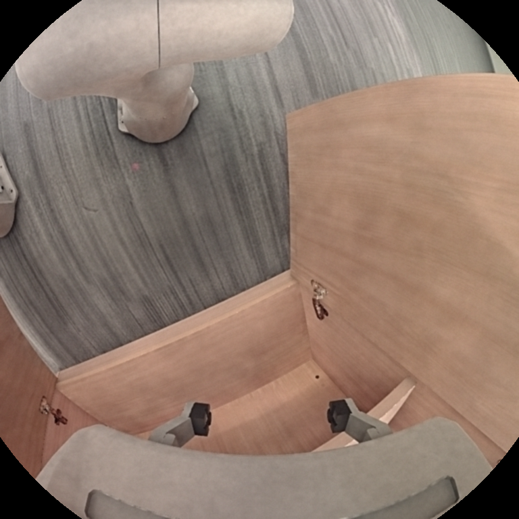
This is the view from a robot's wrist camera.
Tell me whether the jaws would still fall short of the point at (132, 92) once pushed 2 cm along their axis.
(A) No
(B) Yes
B
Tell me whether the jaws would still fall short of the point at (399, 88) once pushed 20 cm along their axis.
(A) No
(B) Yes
A
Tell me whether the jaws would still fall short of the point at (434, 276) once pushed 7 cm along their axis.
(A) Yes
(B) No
A
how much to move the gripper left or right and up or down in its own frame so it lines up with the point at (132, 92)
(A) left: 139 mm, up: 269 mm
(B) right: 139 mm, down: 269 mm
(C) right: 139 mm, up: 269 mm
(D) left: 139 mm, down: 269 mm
A
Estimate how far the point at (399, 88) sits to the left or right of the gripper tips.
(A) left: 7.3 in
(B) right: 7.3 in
B
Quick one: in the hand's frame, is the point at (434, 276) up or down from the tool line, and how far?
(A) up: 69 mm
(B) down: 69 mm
A
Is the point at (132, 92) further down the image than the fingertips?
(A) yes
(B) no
B
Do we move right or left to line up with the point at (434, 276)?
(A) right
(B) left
A
